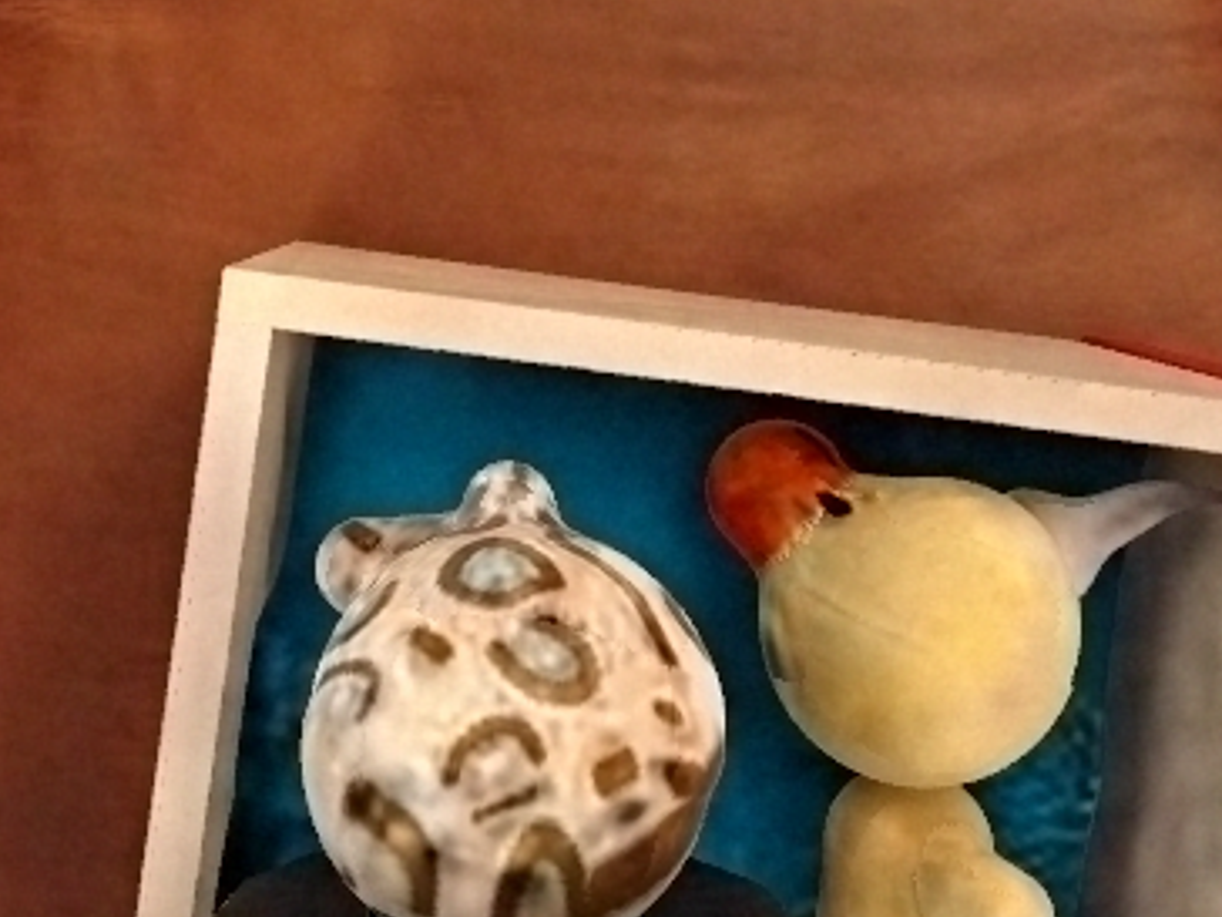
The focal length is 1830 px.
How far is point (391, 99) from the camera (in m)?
0.259
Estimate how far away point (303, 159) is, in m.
0.259
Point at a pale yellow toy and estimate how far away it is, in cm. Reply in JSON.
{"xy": [904, 639], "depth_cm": 17.9}
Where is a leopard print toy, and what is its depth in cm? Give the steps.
Position in the image: (488, 780)
Edge pixels: (308, 801), (708, 801)
Apparent size = 708 - 308 = 400 px
Actual size ≈ 3.3 cm
Depth = focal length × actual size / apparent size = 1830 × 3.3 / 400 = 15.1 cm
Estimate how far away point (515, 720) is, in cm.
14.0
